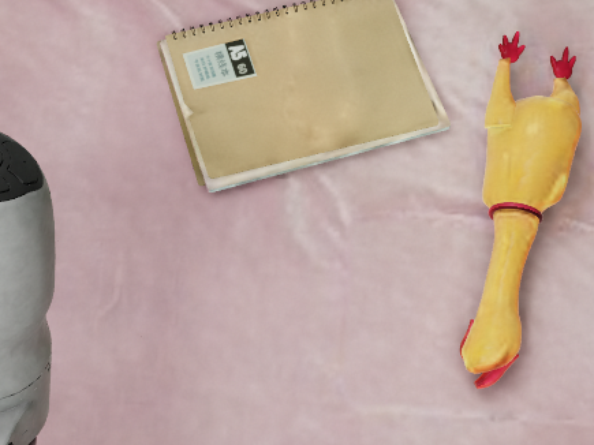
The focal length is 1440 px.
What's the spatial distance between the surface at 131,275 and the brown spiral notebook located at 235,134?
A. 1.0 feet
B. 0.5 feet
B.
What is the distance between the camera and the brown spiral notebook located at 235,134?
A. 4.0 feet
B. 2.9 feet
A.
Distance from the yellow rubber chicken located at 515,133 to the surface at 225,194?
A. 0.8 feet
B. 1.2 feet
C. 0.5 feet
A.
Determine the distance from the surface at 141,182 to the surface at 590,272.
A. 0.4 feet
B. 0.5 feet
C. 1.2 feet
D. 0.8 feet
C.
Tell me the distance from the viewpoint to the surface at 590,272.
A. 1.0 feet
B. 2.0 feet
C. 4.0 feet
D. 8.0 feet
C.
